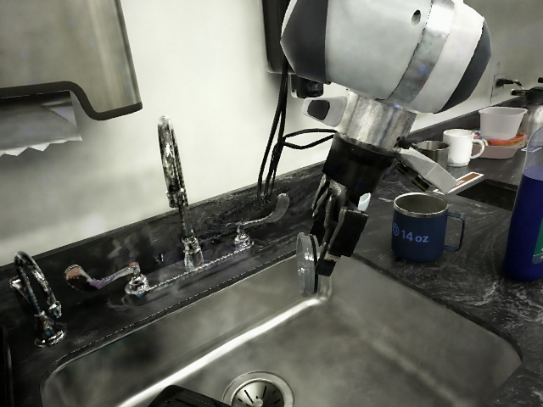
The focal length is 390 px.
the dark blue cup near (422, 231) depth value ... 645 millimeters.
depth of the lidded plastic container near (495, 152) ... 1107 millimeters.
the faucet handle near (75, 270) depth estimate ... 555 millimeters.
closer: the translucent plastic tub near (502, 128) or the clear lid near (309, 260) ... The clear lid.
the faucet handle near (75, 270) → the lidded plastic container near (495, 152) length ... 1104 millimeters.
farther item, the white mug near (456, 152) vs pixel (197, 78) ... The white mug near (456, 152).
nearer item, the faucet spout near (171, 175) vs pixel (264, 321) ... The faucet spout near (171, 175).
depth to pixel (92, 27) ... 388 millimeters.
